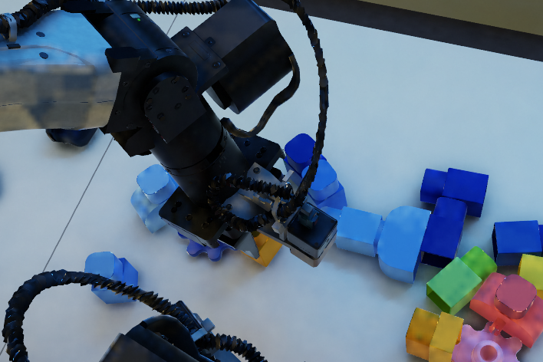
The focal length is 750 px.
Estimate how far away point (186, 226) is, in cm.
60.8
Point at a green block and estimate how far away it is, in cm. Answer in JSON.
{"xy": [472, 267], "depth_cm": 65.7}
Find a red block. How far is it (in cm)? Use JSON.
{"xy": [513, 292], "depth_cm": 61.3}
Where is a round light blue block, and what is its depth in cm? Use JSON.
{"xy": [406, 224], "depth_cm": 68.2}
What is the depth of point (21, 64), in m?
0.407
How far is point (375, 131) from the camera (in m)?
0.765
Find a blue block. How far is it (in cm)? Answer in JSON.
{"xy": [538, 239], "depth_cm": 65.8}
